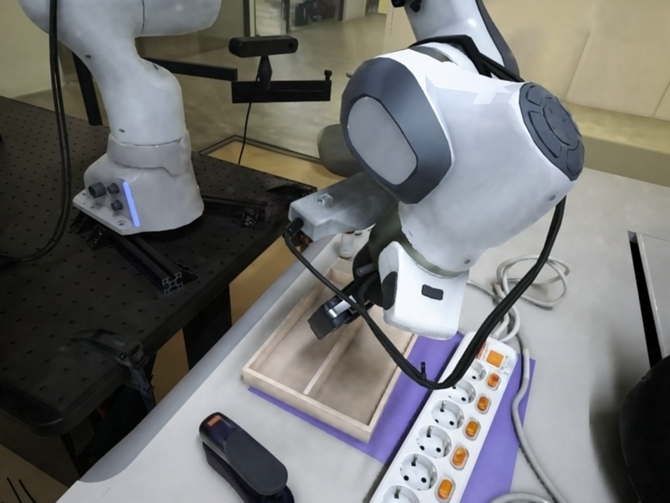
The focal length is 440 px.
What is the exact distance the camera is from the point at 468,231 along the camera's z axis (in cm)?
32.5

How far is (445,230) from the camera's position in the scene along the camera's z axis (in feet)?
1.103

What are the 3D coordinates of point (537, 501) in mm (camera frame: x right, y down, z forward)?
(223, 275, 484)

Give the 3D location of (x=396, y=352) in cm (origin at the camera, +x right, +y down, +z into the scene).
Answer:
(5.1, 8.3, 36.1)

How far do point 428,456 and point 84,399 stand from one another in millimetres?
397

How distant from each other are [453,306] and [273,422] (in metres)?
0.291

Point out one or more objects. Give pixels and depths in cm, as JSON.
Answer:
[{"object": "light grey power cable", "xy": [522, 496], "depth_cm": 48.4}, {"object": "black stapler", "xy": [258, 465], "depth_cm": 43.6}]

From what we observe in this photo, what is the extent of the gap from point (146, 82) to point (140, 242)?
24.5 centimetres

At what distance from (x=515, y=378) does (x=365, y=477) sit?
0.268 metres

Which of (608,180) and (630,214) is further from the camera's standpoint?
(608,180)

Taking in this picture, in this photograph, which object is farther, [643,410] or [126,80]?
[126,80]

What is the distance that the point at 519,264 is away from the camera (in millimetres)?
859

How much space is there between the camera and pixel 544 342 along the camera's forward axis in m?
0.691

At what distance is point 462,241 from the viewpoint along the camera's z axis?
1.102 ft

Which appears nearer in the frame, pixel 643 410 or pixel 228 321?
pixel 643 410

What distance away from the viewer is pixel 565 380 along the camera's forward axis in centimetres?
63.3

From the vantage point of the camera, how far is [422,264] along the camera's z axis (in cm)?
36.8

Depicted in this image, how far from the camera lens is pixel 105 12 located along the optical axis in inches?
21.12
